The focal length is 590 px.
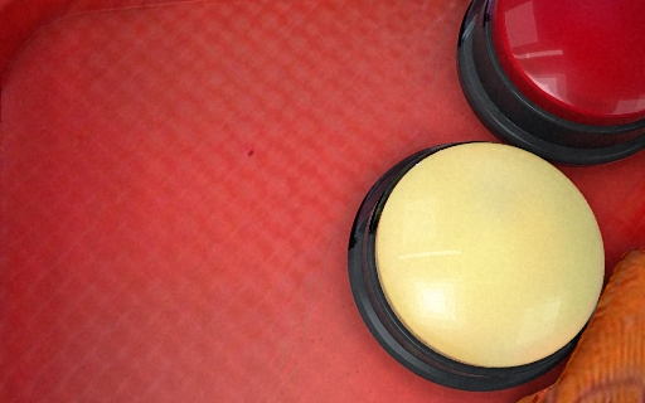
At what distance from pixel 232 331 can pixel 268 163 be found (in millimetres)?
64

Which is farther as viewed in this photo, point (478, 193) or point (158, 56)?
point (158, 56)

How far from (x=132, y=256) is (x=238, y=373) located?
58 mm

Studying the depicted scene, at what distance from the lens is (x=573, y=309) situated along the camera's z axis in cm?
17.5

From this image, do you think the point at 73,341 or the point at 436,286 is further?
the point at 73,341

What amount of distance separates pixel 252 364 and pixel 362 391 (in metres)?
0.040

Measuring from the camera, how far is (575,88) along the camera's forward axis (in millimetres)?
192

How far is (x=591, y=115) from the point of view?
19.3 centimetres

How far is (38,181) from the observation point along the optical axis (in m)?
0.225

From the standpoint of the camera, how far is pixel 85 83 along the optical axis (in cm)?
23.5

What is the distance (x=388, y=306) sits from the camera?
0.185 m

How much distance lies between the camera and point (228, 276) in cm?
21.6

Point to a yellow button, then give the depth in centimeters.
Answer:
(444, 277), 17.4 centimeters

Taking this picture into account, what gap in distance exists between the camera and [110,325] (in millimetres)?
212

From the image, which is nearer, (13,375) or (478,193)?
(478,193)

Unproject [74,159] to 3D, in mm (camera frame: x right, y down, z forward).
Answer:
(-96, -16, 227)

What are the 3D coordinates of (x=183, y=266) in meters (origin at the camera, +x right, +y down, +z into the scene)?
(-0.051, 0.024, 0.217)

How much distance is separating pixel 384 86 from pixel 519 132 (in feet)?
0.179
